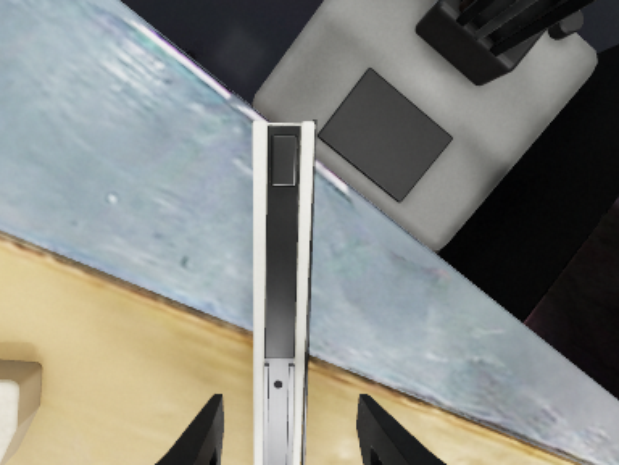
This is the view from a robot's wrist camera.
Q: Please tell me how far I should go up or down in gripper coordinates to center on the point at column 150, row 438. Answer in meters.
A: Down: 0.02 m
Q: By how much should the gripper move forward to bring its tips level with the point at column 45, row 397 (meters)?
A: 0.01 m
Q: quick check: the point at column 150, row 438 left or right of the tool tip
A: Left
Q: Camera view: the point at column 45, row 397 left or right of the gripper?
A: Left
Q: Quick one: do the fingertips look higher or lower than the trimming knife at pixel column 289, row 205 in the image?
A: Lower
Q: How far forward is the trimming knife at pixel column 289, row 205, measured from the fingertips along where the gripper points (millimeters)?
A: 16 mm
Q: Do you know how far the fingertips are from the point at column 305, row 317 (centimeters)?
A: 3 cm
